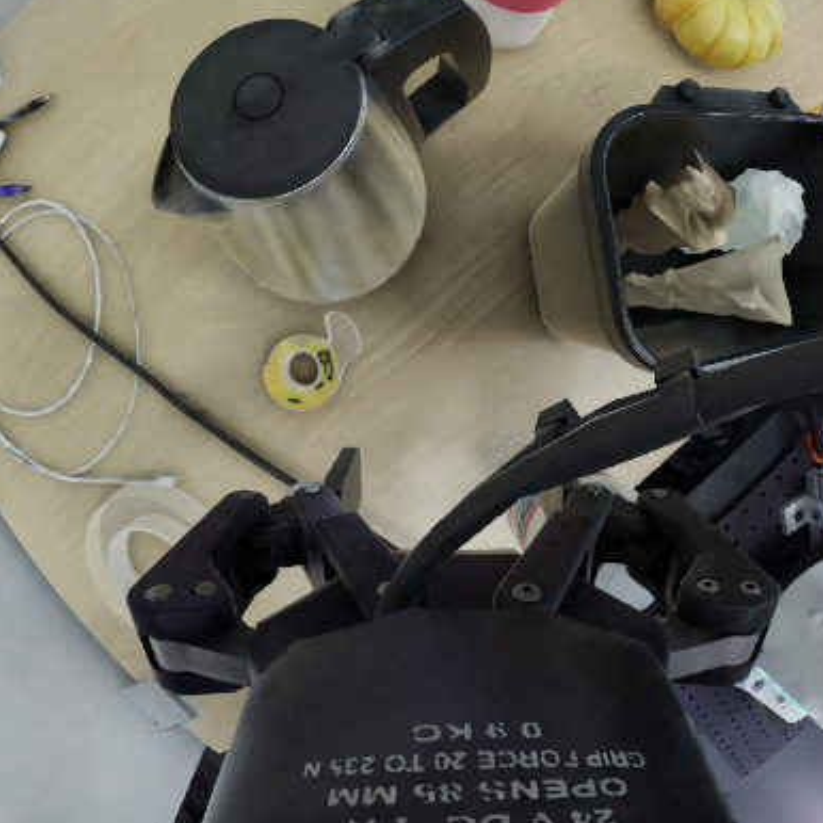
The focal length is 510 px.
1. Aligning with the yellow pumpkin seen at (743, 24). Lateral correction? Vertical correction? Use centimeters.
right 25 centimeters and up 29 centimeters
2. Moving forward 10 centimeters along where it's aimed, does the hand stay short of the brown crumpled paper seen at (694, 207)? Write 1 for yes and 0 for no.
0
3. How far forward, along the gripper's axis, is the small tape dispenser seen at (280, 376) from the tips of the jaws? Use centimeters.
~15 centimeters
